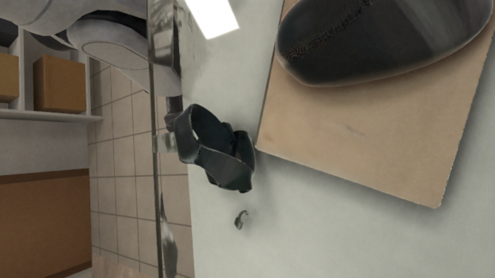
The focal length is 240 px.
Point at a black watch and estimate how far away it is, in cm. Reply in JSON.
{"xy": [222, 147], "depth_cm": 20.8}
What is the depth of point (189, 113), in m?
0.167
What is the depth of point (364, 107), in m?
0.142
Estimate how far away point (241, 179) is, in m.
0.163
